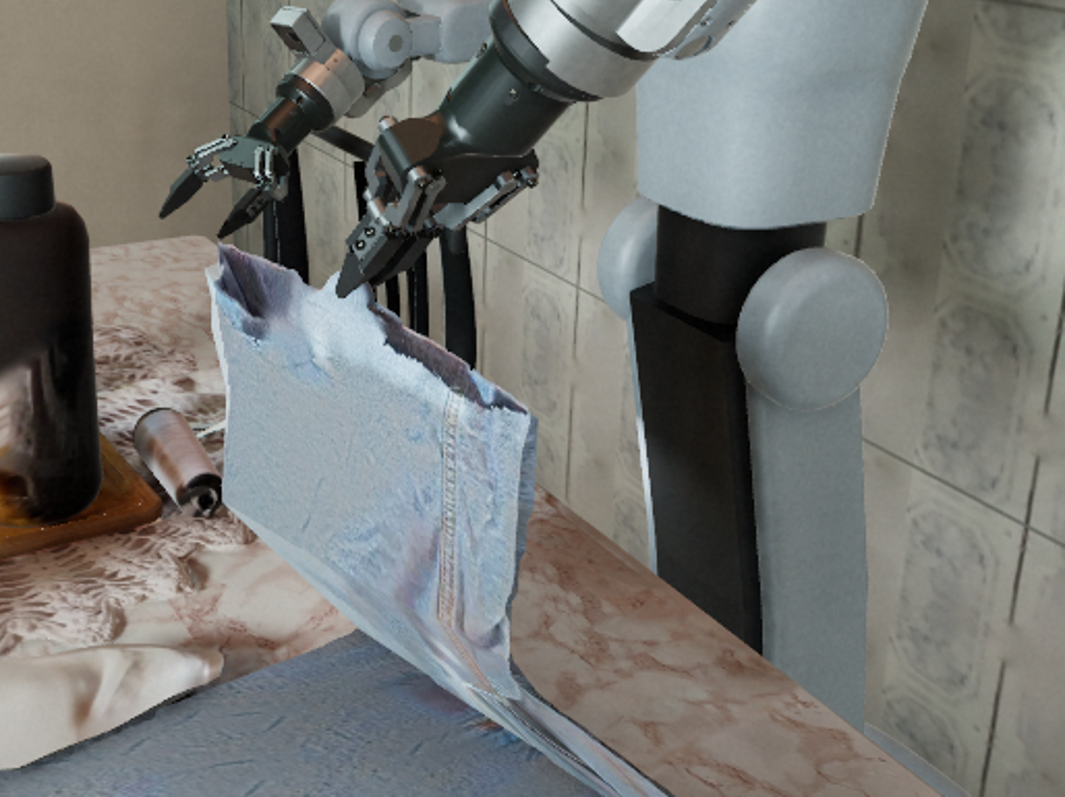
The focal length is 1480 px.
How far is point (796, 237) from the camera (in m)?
1.312
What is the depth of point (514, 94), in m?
0.663
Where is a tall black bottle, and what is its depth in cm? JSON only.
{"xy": [7, 473], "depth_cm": 114.6}
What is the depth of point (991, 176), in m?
1.618
